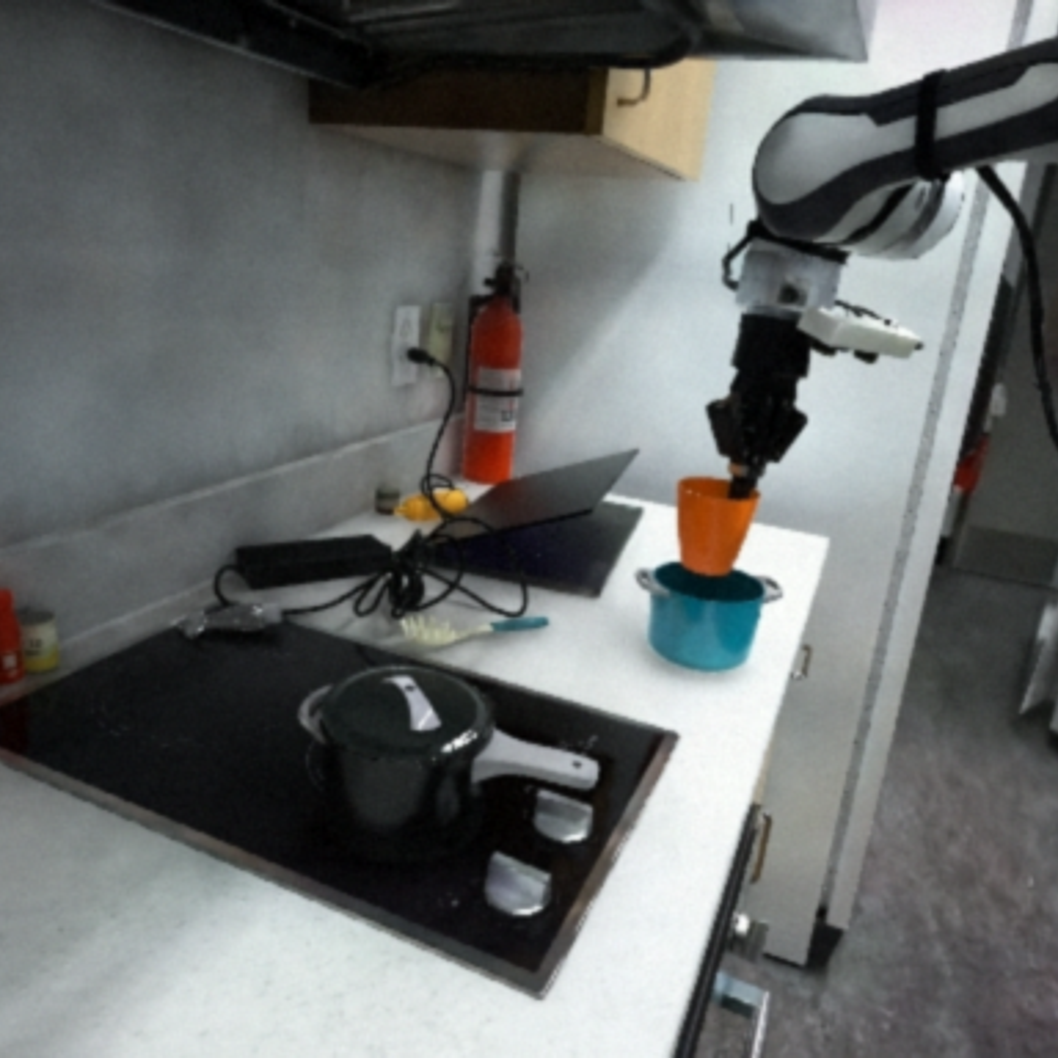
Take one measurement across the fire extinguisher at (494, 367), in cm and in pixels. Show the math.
True size ~ 8.8 cm
Edges: (465, 366), (520, 369)
Size in the image = sqrt((520 - 465)**2 + (369 - 366)**2) = 55 px
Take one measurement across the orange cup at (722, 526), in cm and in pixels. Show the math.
True size ~ 6.8 cm
Edges: (677, 526), (752, 526)
Size in the image = 752 - 677 = 75 px
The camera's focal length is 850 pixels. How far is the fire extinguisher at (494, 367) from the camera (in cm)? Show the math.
Distance from the camera = focal length * true size / size in the image = 850 * 8.8 / 55 = 136.0 cm
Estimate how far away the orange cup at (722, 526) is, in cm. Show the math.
Distance from the camera = focal length * true size / size in the image = 850 * 6.8 / 75 = 77.1 cm
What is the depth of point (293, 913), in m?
0.500
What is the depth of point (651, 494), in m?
1.476
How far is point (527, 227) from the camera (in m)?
1.437
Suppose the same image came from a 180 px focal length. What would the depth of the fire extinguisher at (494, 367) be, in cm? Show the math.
Distance from the camera = focal length * true size / size in the image = 180 * 8.8 / 55 = 28.8 cm
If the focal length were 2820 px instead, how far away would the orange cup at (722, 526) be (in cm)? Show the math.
Distance from the camera = focal length * true size / size in the image = 2820 * 6.8 / 75 = 255.7 cm
